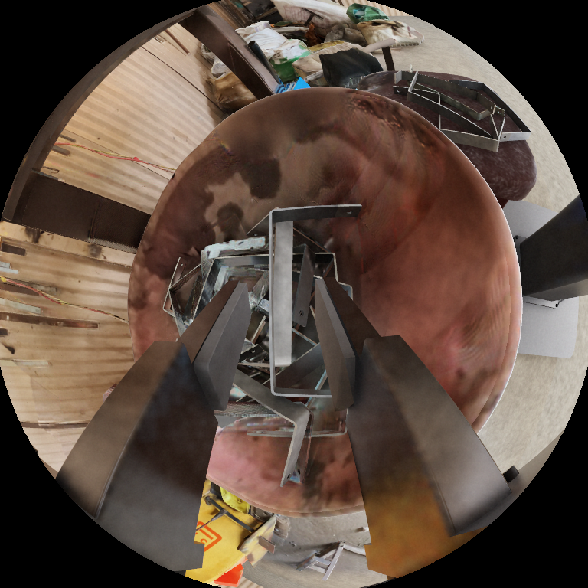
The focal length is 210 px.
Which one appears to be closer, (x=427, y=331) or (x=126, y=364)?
(x=427, y=331)

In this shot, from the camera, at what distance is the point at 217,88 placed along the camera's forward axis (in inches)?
32.11

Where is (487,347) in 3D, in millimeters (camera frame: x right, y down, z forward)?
(88, 24, 64)

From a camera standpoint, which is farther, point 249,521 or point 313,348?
point 249,521

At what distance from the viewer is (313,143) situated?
0.513 ft

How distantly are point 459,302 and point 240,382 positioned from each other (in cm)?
15.5

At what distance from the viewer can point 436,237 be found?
0.366ft

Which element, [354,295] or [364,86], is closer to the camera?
[354,295]

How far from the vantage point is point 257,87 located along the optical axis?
1.328 feet

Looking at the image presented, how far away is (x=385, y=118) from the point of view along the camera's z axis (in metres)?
0.098

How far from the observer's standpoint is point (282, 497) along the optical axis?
11.4 centimetres

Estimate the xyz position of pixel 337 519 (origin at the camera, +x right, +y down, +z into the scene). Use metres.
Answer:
(0.181, 0.943, 0.488)

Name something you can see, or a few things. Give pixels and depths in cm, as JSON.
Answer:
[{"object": "metal bracket", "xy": [322, 210], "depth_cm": 16.5}]

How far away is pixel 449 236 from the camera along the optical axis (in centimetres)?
10.0

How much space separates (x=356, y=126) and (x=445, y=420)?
0.182 meters

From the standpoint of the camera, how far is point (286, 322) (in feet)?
0.537

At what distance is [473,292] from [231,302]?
0.115 meters

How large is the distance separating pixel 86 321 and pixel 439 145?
44.80 inches
